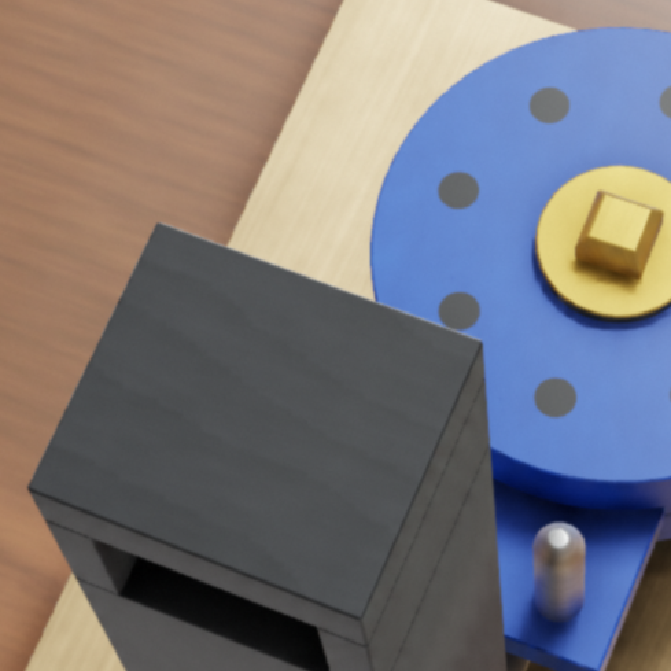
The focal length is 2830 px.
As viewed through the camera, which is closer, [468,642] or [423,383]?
[423,383]

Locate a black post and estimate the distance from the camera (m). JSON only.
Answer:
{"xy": [280, 561], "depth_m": 0.228}

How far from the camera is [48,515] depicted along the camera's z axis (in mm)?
237

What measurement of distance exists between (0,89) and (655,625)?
153 mm

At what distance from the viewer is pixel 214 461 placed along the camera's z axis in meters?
0.232

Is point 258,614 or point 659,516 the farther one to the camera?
point 659,516

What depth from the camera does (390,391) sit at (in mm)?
233

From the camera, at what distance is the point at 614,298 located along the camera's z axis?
402 mm

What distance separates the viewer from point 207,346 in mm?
236

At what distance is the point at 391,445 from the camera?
0.231 meters

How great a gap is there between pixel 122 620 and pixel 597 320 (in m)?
0.155

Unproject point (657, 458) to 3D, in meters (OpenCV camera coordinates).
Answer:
(0.045, 0.017, 0.395)

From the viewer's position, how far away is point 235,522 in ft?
0.753

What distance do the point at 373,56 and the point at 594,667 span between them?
0.135m

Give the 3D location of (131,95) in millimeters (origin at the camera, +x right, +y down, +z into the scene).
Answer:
(-36, -43, 502)

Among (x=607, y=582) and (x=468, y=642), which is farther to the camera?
(x=607, y=582)

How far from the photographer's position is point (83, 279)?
489mm

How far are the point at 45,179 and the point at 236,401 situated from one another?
10.57 inches
